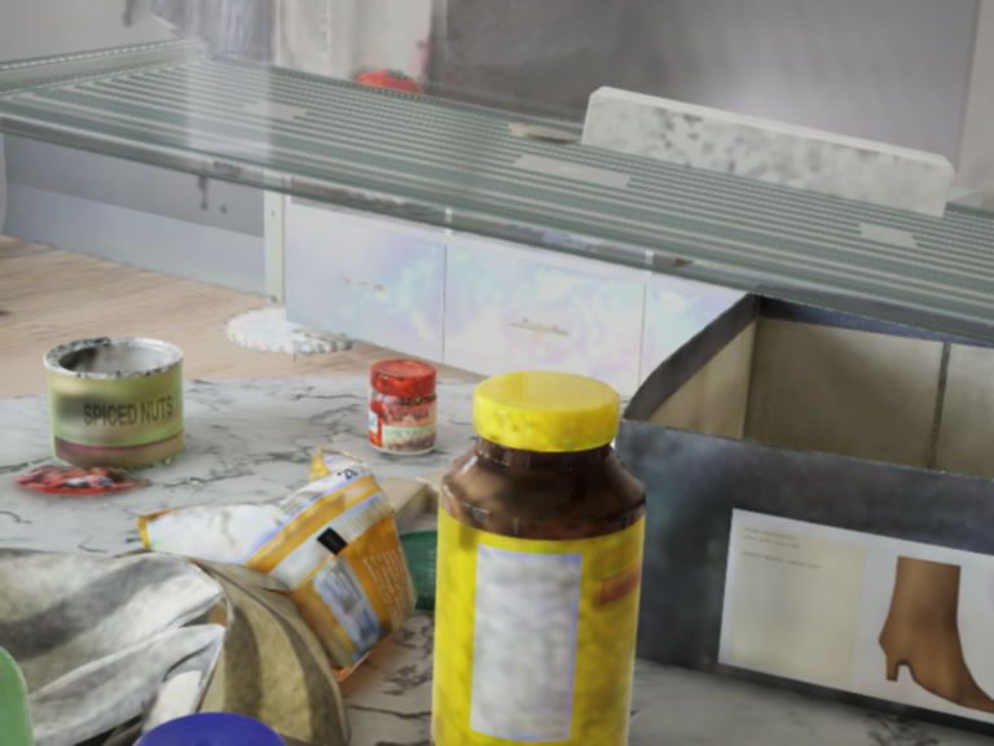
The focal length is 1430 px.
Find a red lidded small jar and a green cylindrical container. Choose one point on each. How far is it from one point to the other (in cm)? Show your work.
Red lidded small jar: at (391, 430), depth ≈ 92.0 cm
Green cylindrical container: at (91, 418), depth ≈ 86.6 cm
Difference in the image plane ≈ 17.9 cm
Depth difference = 92.0 - 86.6 = 5.4 cm
Distance = √(difference in the image plane² + depth difference²) = √(17.9² + 5.4²) = 18.7 cm
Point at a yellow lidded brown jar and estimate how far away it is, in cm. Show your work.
Pixel: (539, 545)
Opposite edges: (436, 588), (639, 595)
Size in the image = √((639 - 436)² + (595 - 588)²) = 203 px
Actual size ≈ 7.8 cm
Depth = focal length × actual size / size in the image = 1430 × 7.8 / 203 = 54.9 cm
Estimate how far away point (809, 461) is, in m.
0.614
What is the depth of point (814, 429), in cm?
92.5
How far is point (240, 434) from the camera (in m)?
0.952
